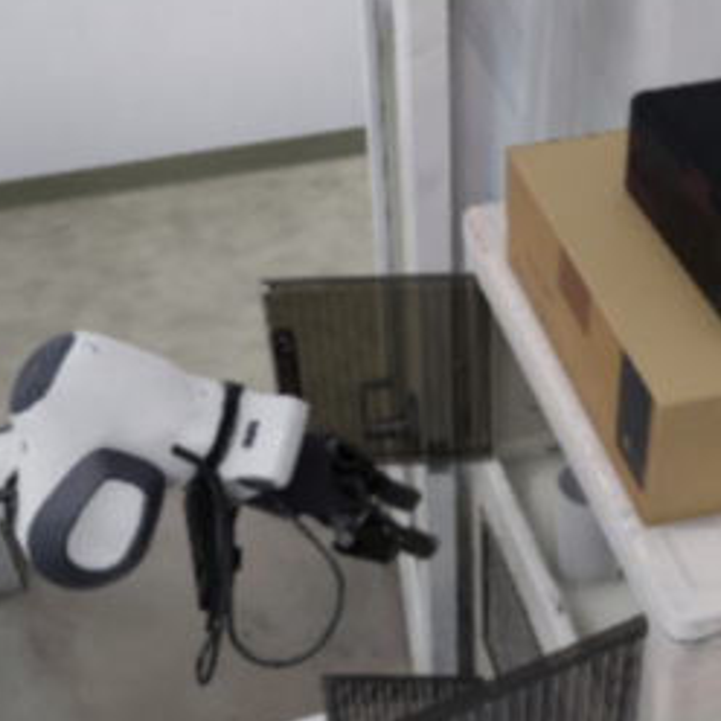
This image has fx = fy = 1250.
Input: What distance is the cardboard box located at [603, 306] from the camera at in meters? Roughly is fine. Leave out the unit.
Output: 0.8
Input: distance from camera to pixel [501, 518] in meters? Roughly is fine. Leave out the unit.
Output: 1.1
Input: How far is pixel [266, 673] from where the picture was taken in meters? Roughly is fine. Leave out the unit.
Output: 2.6
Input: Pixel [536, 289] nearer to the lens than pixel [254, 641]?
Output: yes
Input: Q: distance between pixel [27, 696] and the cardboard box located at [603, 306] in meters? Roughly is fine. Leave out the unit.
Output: 2.2
